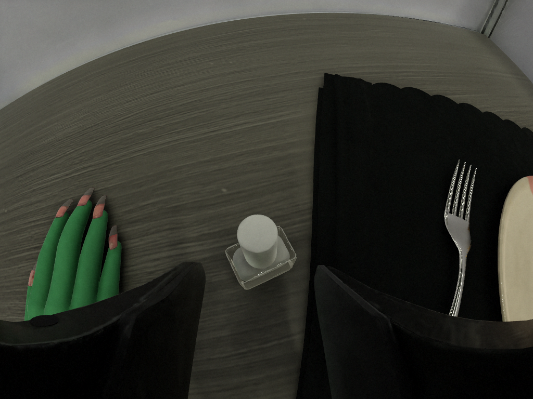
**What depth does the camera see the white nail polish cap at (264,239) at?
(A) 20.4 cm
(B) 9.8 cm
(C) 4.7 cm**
(B) 9.8 cm

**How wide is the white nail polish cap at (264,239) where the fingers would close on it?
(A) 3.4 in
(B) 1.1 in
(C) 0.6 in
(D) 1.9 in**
(C) 0.6 in

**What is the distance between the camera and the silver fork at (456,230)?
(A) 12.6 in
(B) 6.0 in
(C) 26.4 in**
(B) 6.0 in

